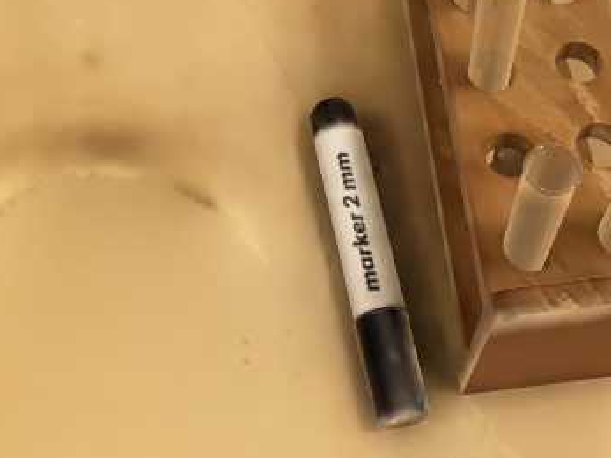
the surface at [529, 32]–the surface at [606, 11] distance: 2.4cm
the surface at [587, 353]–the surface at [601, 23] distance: 9.7cm
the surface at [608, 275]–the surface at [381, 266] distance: 8.7cm
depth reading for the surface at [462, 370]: 28.5cm
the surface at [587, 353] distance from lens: 25.8cm
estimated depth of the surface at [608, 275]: 22.6cm
